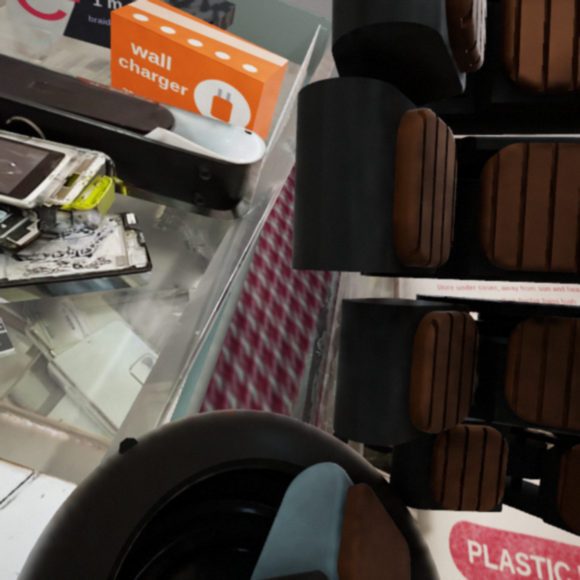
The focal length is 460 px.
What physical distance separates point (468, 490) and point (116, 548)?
0.07m

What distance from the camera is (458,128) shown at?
7.5cm

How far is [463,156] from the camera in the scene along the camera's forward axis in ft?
0.23

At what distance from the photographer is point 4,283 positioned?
38.7 cm

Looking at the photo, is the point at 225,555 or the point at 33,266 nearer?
the point at 225,555

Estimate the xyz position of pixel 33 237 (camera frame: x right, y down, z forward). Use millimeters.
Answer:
(-227, -46, 408)

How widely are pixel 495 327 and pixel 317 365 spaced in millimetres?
1752

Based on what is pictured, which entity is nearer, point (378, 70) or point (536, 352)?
point (378, 70)

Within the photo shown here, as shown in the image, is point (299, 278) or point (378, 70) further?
point (299, 278)

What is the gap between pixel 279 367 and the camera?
1.76 metres

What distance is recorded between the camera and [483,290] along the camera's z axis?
1.11m

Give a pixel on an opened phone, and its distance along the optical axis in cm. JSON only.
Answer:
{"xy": [117, 246], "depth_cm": 44.5}

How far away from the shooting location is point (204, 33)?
0.57 meters

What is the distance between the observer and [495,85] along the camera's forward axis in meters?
0.06

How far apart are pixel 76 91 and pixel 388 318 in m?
0.53

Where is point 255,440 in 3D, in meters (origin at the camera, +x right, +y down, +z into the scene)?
(-0.007, 0.030, 0.091)

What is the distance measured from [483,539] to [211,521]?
78.1 centimetres

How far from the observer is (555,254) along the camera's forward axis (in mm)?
63
